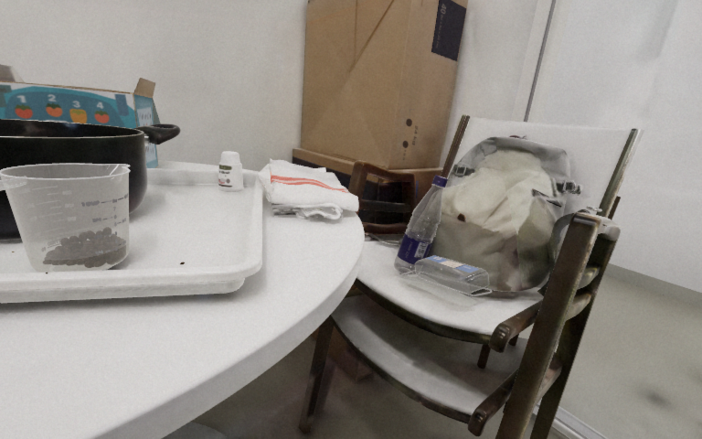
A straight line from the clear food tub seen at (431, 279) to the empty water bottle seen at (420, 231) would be 10.6 centimeters long.
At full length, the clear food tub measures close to 15.3 centimeters.
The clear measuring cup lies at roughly 25.1 centimeters from the camera.
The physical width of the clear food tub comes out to 8.0 centimeters.
